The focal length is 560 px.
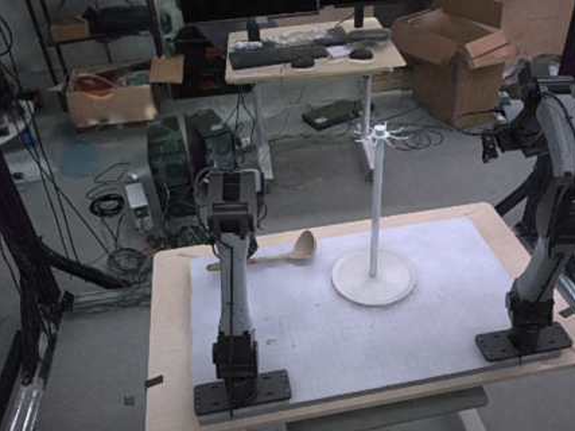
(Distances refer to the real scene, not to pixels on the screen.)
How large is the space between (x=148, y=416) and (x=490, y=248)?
96.5cm

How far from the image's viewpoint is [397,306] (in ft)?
4.426

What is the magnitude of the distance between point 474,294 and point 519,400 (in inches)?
27.75

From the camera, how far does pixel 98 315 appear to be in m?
2.281

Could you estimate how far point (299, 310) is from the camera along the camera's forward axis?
4.463 feet

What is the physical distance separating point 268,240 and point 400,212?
4.051 feet

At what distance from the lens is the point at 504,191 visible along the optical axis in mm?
2766

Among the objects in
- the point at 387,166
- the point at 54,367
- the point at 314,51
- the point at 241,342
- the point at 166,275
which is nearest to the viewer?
the point at 241,342

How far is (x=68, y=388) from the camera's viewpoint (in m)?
2.009

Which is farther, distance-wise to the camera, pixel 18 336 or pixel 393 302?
pixel 18 336

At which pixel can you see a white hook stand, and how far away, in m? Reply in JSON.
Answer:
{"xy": [357, 272], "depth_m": 1.434}

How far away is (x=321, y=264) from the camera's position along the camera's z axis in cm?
148.6

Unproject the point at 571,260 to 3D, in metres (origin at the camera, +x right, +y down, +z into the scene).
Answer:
(1.143, 0.181, 2.246)

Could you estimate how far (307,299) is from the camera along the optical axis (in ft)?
4.551

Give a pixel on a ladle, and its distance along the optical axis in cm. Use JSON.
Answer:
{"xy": [299, 249], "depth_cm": 152.1}

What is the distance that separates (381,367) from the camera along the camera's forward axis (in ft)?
3.978

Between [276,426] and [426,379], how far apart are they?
2.628ft

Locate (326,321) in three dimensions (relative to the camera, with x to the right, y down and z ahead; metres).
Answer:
(0.092, 0.249, 1.327)

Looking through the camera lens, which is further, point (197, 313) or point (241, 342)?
point (197, 313)
